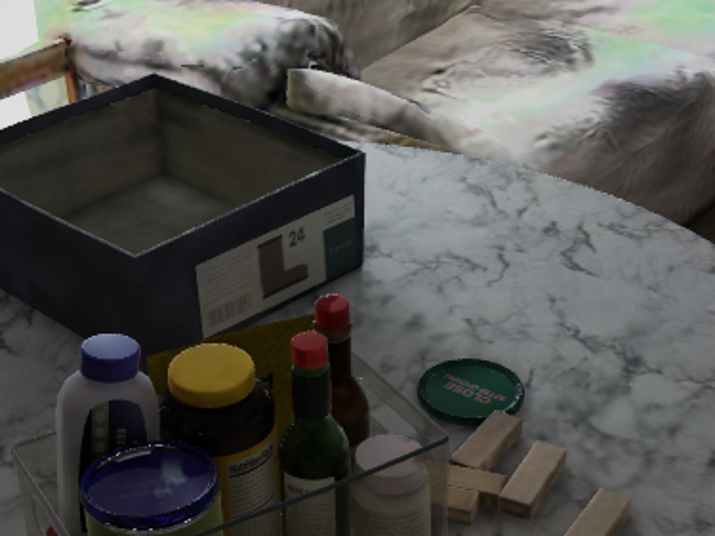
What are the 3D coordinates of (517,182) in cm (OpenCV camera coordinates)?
(16.7, -9.0, 154.2)

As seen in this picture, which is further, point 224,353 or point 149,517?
point 224,353

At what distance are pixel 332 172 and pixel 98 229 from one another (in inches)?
11.18

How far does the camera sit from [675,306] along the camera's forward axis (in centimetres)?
132.2

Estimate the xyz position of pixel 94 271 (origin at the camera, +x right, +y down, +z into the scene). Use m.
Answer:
(-0.222, 0.003, 1.227)

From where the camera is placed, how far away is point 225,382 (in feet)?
3.058

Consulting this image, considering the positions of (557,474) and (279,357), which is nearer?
(279,357)

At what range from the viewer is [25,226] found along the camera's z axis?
50.44 inches

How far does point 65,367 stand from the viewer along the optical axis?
1.249 metres

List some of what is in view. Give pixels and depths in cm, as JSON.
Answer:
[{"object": "blue lid", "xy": [168, 474], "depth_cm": 90.3}, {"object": "green round lid", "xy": [441, 390], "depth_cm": 120.4}, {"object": "dark box", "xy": [224, 203], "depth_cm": 150.6}]

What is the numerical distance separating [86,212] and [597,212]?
518 mm

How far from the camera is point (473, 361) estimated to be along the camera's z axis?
1.236 m

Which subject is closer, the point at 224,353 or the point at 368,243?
the point at 224,353

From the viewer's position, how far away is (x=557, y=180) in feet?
5.067

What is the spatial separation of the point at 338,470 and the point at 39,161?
620mm

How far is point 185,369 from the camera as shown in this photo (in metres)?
0.945

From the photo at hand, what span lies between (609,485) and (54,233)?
50.8 centimetres

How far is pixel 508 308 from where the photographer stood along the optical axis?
132.3cm
